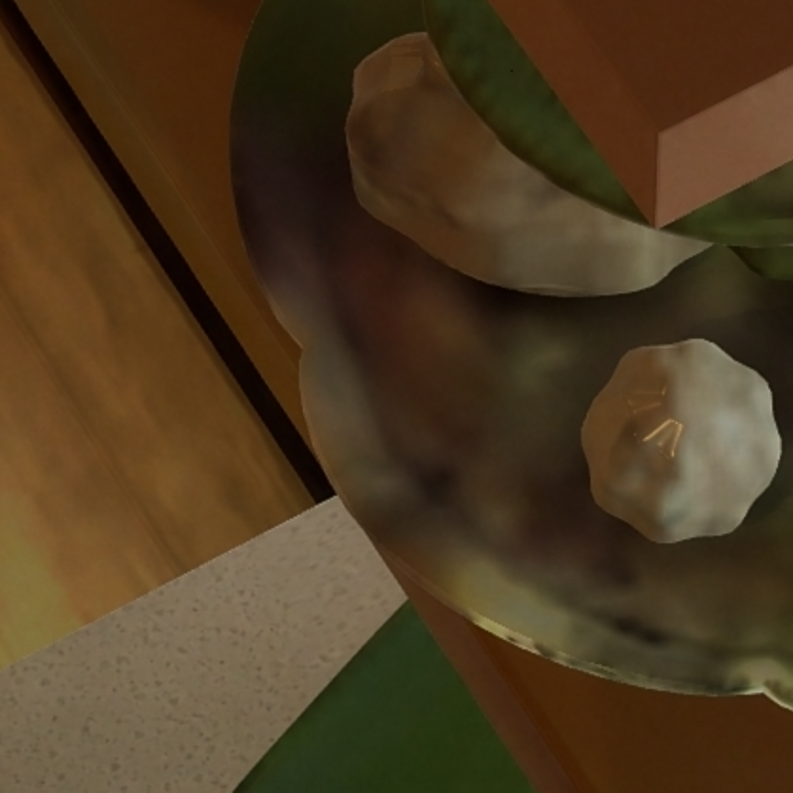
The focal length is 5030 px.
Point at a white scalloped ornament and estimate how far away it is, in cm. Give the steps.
Location: (655, 417)
Endpoints: (628, 523), (734, 361)
Size in pixels = √((734 − 628)² + (523 − 361)²) = 194 px
True size ≈ 4.6 cm
Depth = focal length × true size ÷ size in pixels = 5030 × 4.6 ÷ 194 = 119.3 cm
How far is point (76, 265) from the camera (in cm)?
308.7
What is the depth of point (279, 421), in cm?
301.6
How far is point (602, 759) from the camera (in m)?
1.290
